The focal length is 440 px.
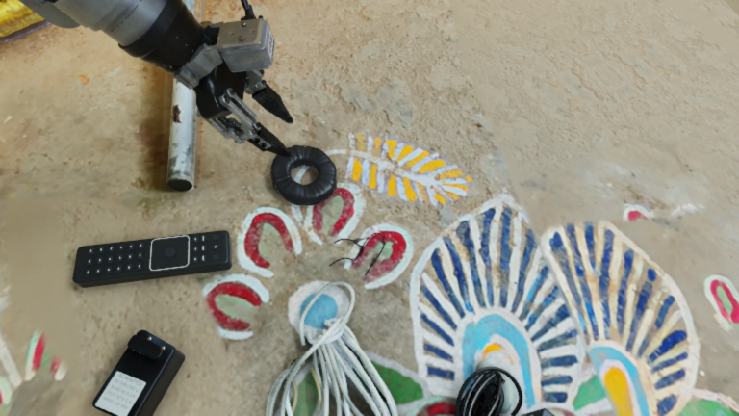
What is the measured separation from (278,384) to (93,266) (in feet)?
0.764

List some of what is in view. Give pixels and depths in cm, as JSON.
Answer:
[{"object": "black adapter", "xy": [138, 369], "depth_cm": 39.3}, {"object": "black remote", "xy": [170, 263], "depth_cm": 46.7}, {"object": "long cylinder", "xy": [185, 174], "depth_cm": 51.6}]

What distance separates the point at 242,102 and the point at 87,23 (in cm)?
13.9

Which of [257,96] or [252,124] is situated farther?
[257,96]

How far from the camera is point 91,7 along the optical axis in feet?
1.096

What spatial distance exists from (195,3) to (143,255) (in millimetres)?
406

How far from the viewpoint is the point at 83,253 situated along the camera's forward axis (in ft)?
1.524

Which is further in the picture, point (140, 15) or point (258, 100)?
point (258, 100)

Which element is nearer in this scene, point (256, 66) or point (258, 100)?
point (256, 66)

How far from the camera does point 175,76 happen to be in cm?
39.9

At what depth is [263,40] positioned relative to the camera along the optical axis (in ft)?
1.301

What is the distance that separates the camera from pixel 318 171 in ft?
1.779

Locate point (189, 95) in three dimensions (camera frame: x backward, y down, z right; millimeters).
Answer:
(-571, -147, -237)

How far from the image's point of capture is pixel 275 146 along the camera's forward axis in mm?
494

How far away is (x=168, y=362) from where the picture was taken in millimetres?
400

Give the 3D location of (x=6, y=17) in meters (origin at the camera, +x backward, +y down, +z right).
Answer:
(-0.608, -0.265, -0.507)

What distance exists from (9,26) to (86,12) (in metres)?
0.415

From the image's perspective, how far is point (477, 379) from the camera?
0.417m
